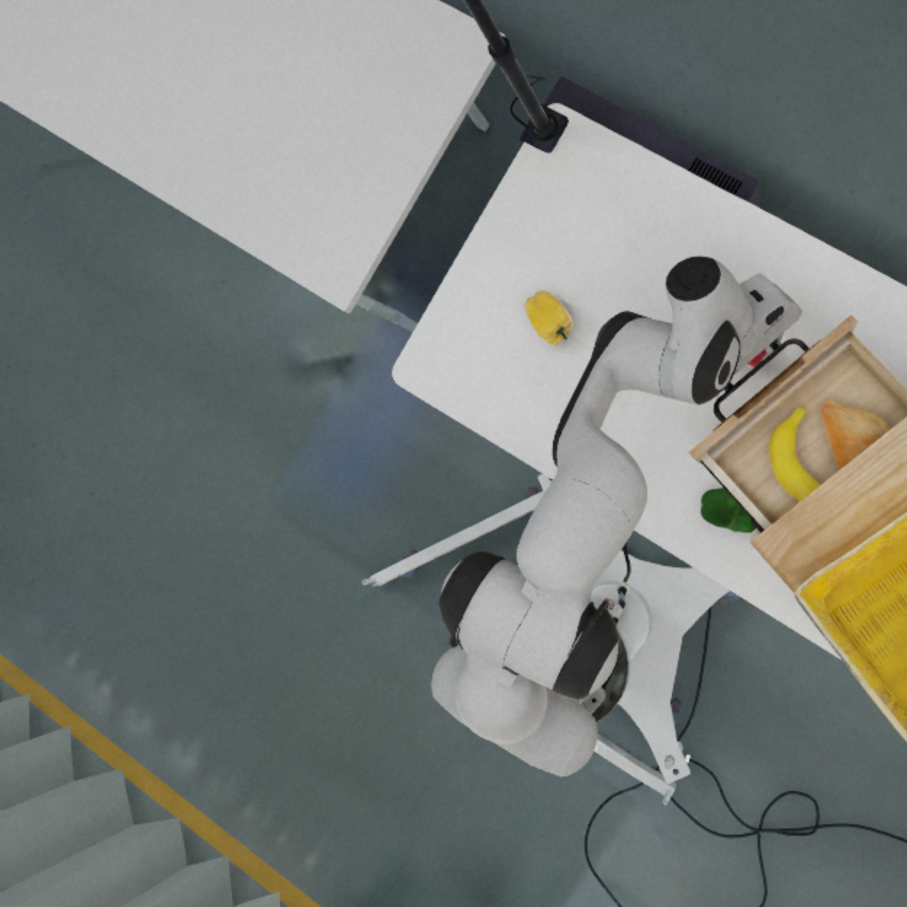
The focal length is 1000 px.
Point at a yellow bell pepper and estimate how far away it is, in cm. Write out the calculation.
Location: (550, 308)
Edges: (532, 296), (564, 339)
Size in pixels = √((564 − 532)² + (339 − 296)²) = 54 px
Actual size ≈ 9.6 cm
Distance = focal length × actual size ÷ size in pixels = 1000 × 9.6 ÷ 54 = 177.8 cm
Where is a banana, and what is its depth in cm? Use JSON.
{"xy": [782, 438], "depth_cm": 149.3}
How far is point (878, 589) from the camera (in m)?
1.36
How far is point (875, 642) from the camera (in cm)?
136.0
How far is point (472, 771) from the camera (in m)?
2.57
